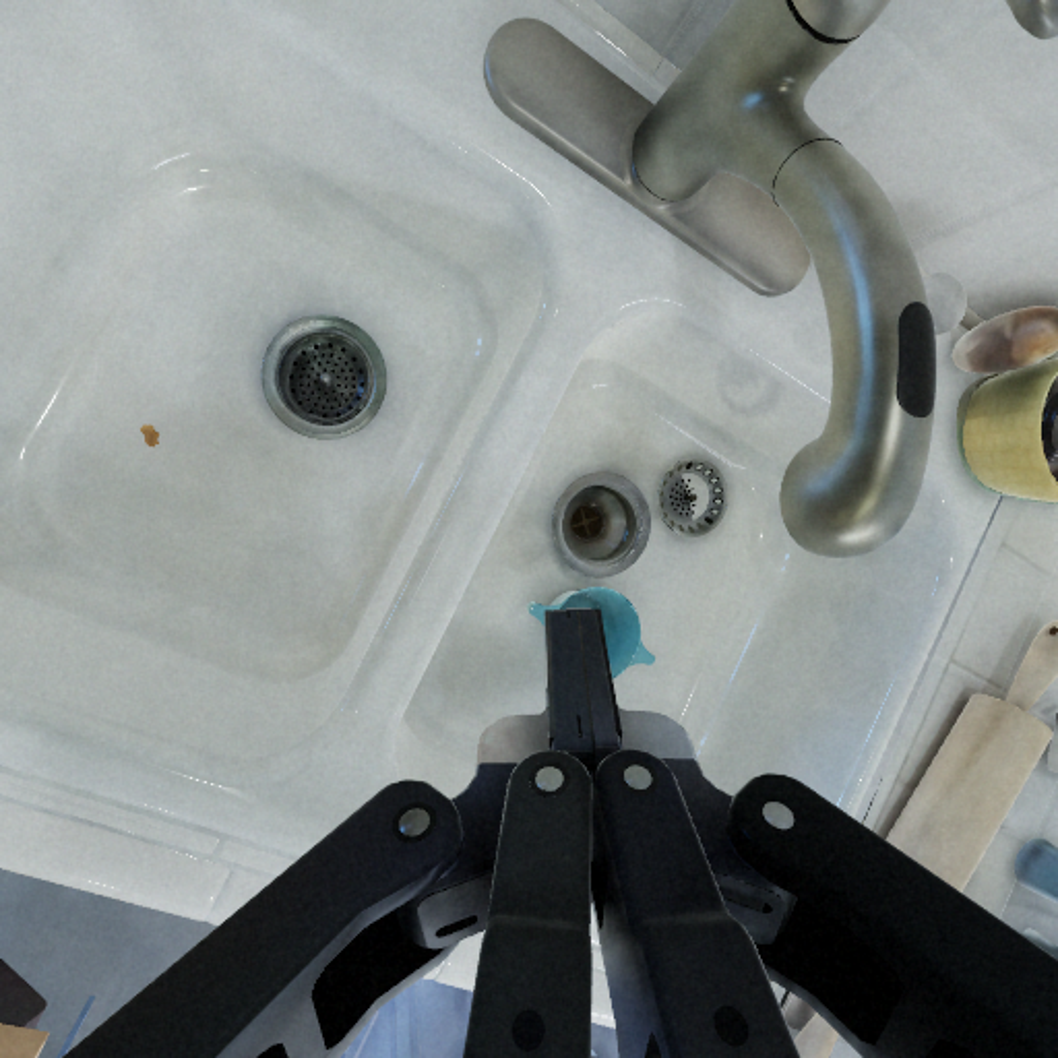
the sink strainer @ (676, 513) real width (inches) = 3.3
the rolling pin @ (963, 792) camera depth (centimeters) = 45.0
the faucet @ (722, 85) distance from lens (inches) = 11.1
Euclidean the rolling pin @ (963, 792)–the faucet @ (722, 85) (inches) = 20.5
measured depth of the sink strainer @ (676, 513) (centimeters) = 64.1
